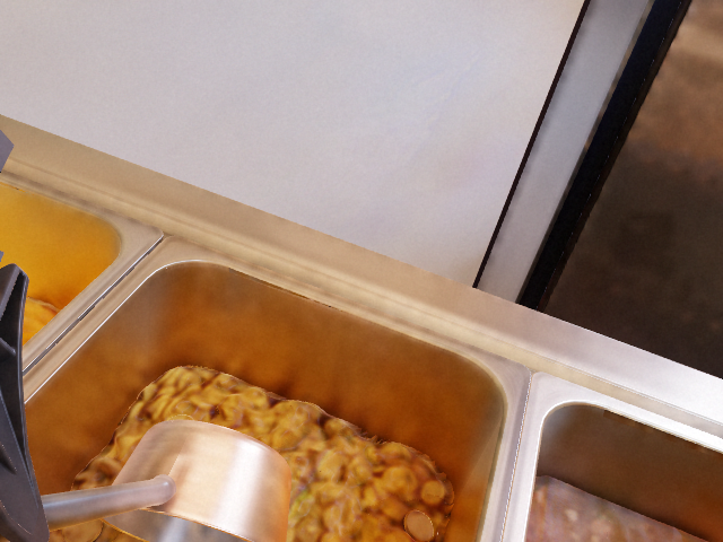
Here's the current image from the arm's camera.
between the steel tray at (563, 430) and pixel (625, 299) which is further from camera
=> pixel (625, 299)
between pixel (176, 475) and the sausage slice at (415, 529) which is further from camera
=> sausage slice at (415, 529)
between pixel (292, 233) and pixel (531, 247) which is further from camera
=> pixel (531, 247)
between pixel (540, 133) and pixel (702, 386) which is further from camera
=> pixel (540, 133)
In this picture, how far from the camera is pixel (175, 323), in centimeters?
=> 65.3
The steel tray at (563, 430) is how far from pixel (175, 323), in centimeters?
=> 34.4
